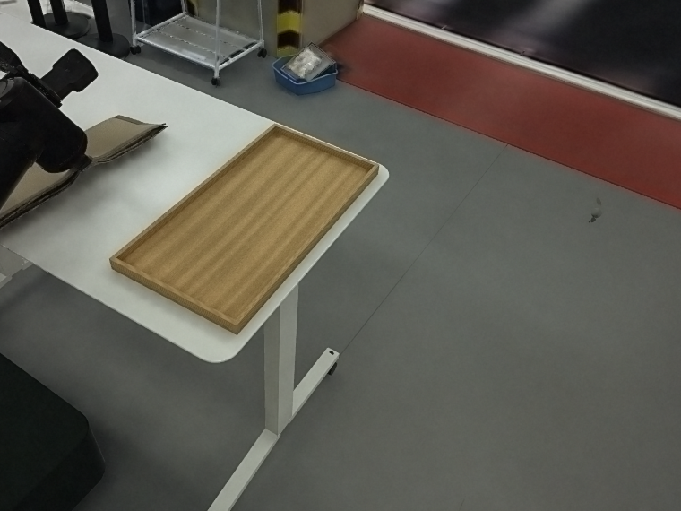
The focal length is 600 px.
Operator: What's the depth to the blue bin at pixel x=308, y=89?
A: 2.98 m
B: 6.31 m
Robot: A
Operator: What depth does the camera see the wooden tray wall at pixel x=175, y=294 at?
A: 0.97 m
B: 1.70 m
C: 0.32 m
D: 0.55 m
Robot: A
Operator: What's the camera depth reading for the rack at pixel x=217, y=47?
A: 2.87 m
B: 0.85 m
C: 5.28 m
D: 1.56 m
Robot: A
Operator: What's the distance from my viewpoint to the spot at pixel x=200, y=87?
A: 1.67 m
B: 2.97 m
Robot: B
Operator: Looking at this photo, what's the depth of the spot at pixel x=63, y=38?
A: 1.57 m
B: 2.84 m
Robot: A
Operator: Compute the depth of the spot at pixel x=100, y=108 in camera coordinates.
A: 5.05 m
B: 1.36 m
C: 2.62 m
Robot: B
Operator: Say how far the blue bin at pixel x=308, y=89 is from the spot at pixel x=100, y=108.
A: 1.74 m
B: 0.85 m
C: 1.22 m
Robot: A
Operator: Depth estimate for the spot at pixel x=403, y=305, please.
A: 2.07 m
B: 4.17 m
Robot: A
